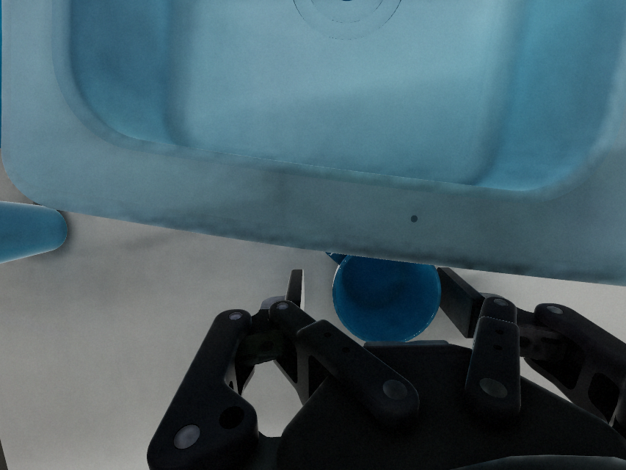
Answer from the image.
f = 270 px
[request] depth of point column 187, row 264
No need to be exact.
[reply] 19cm
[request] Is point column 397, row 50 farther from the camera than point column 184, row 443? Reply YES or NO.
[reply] YES
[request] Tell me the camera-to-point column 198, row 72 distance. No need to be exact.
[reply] 14cm
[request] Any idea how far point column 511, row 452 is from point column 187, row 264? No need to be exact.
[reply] 19cm
